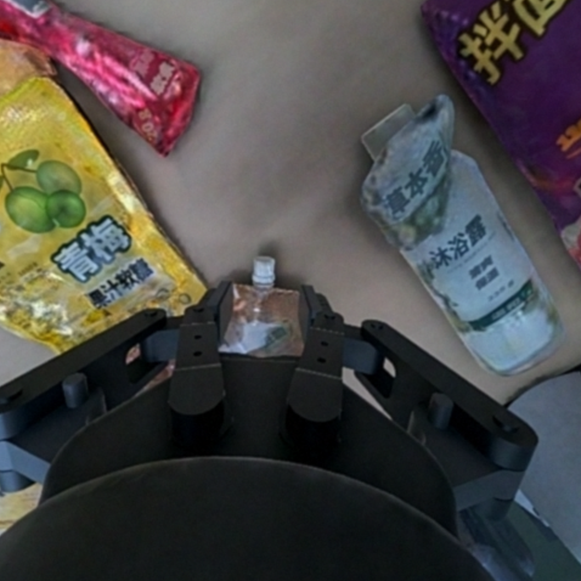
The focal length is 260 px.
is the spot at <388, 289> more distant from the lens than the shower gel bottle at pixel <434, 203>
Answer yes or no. Yes
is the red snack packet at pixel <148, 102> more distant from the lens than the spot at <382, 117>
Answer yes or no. No
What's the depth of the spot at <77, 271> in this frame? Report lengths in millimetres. Somewhere near 194 mm.
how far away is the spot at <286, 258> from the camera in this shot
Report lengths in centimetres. Estimated at 22.9 cm.
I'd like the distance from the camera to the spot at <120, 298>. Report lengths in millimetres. Maybe 211 mm.
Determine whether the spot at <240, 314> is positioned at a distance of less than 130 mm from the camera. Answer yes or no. No
